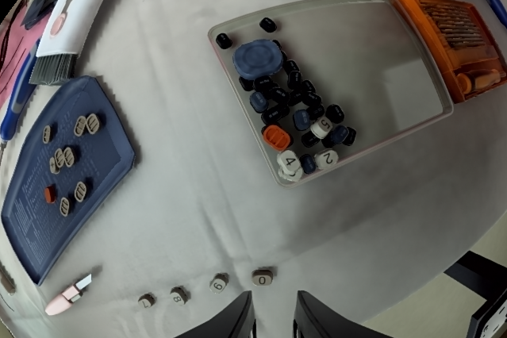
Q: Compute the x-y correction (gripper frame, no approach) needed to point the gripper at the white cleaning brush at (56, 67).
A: 5.0 inches to the left, 4.8 inches up
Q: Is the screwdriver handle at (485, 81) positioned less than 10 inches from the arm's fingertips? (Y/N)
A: Y
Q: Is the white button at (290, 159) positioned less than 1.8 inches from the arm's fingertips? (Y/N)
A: N
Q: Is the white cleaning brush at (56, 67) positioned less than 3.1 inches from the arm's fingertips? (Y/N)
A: N
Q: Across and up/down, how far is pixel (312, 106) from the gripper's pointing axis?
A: 0.7 inches to the right, 3.2 inches up
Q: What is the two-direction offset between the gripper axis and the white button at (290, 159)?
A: 0.3 inches to the right, 2.2 inches up
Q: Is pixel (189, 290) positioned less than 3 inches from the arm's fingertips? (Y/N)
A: Y
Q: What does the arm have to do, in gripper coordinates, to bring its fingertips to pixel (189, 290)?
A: 1.8 inches to the left, 0.6 inches down, 1.0 inches forward
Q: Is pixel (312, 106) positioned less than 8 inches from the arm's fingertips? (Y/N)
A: Y
